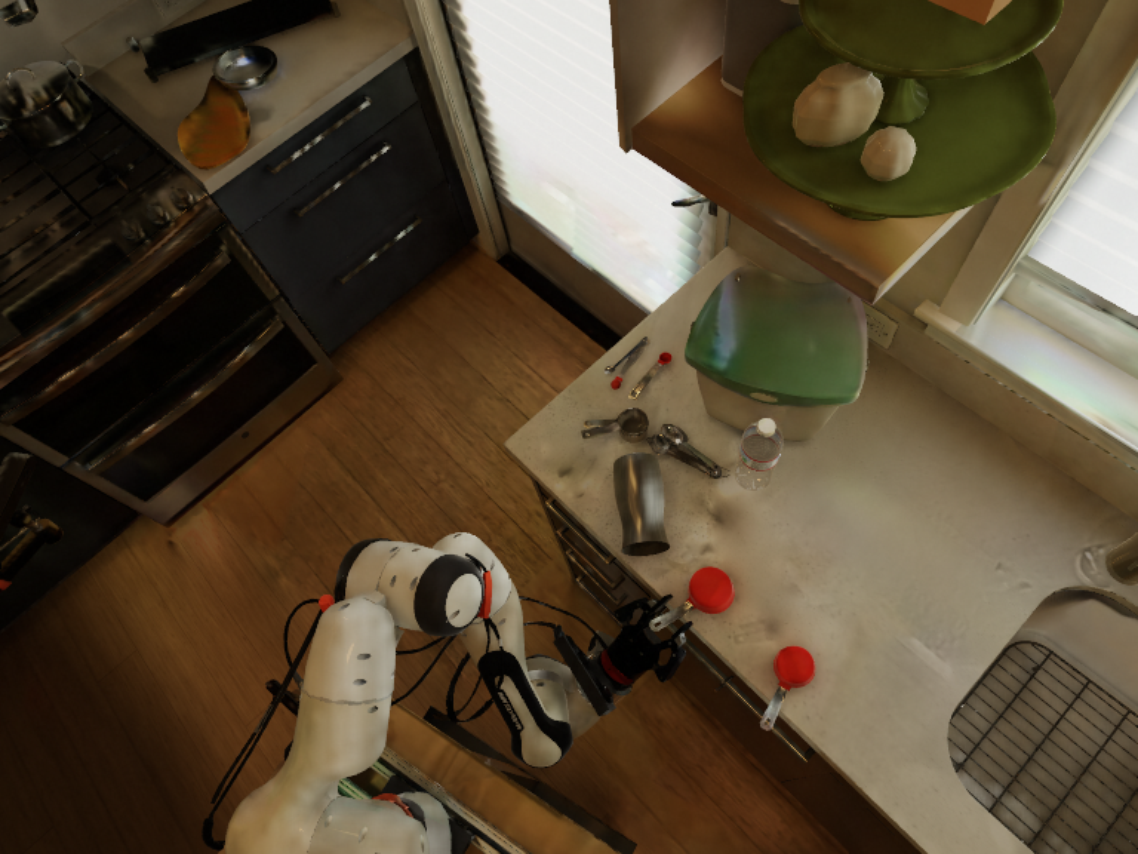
the drawer located at <363, 119> len (metres): 0.6
farther object (the bin located at <746, 361> | the small shiny metal dish located at <257, 68>): small shiny metal dish
the red measuring cup located at <710, 590> distance to camera (metres): 1.2
